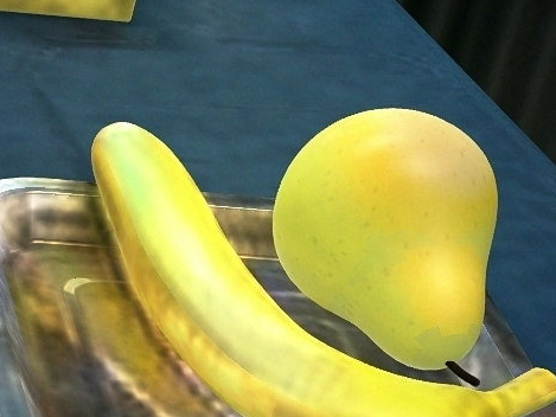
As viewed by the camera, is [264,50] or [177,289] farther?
[264,50]

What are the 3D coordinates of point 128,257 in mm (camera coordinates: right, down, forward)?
(-48, 16, 610)

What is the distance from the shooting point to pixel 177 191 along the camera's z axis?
62.4 centimetres

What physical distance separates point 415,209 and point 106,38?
23.8 cm

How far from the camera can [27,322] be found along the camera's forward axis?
604 millimetres

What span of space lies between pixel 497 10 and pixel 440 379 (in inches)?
20.48

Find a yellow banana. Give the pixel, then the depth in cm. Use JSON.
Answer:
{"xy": [176, 225], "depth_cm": 61.0}

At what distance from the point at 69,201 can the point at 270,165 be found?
0.116m

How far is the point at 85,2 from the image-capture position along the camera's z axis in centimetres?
80.5

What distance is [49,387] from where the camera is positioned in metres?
0.578

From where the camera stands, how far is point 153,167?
631 millimetres

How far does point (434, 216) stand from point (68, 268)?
126 millimetres

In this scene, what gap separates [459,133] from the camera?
0.626 meters

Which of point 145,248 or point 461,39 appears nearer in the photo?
point 145,248

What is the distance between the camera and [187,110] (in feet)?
2.499

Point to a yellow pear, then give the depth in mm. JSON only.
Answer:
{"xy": [392, 193], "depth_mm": 605}

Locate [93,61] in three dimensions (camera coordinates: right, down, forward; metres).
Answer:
(-0.076, -0.061, 0.778)

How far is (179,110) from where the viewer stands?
760 millimetres

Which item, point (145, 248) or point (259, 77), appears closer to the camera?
point (145, 248)
